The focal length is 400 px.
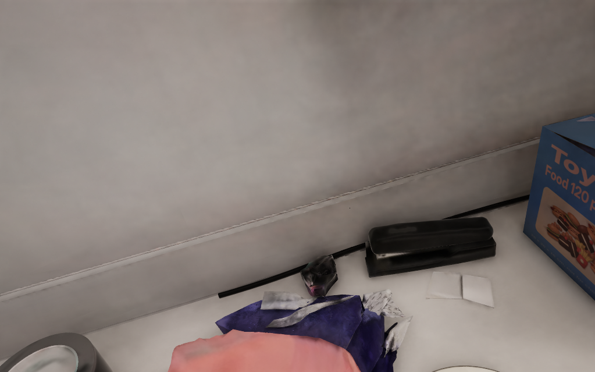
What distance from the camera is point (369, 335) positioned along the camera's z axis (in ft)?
1.402

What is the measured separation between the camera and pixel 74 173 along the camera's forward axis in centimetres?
43.8

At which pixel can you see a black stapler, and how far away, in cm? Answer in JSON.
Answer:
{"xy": [409, 238], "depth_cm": 51.0}

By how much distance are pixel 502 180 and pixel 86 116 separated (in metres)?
0.530

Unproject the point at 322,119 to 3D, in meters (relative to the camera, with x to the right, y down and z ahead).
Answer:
(0.029, -0.077, 0.469)

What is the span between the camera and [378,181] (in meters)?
0.534

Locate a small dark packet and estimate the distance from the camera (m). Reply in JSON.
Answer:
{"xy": [316, 273], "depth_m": 0.512}

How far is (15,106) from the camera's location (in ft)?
1.281

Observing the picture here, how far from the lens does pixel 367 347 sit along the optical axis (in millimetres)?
418

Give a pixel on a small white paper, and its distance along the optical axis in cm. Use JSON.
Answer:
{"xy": [442, 280], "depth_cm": 50.7}

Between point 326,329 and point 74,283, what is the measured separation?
31.6 centimetres

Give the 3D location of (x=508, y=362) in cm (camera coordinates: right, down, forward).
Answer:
(21.4, 17.9, 41.0)

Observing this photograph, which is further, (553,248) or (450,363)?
(553,248)

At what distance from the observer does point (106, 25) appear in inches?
14.65

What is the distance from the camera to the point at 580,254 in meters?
0.449

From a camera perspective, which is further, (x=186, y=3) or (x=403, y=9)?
(x=403, y=9)

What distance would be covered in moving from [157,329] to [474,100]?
0.500 m

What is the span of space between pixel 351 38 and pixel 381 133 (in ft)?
0.407

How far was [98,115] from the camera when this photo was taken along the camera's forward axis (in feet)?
1.351

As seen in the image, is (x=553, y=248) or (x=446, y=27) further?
(x=553, y=248)
